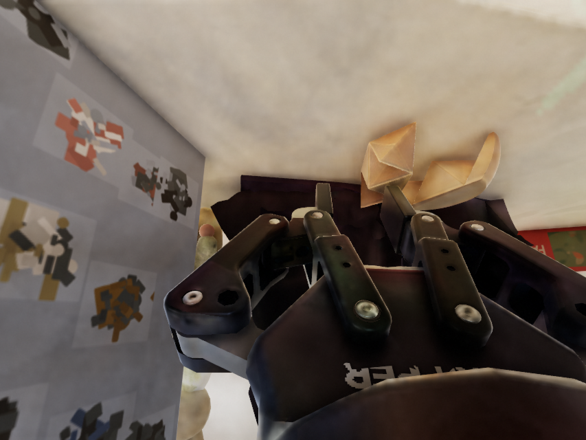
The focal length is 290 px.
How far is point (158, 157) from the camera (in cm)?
13.3
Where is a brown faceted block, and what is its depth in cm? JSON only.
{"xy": [398, 164], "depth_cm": 14.4}
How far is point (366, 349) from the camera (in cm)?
6.9
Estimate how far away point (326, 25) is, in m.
0.096
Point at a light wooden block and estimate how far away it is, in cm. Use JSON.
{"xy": [440, 193], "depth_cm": 16.9}
